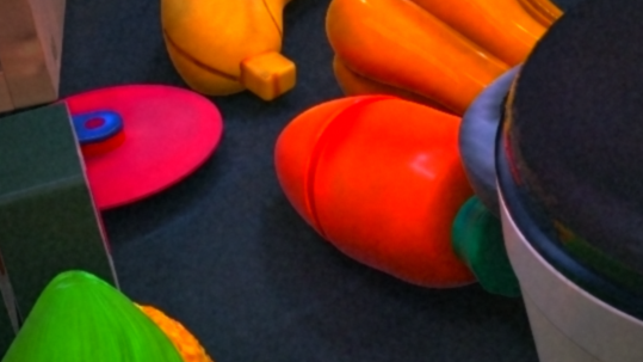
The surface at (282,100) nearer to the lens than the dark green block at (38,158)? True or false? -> False
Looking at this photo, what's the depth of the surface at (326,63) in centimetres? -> 41.1 centimeters
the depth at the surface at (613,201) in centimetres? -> 21.3 centimeters
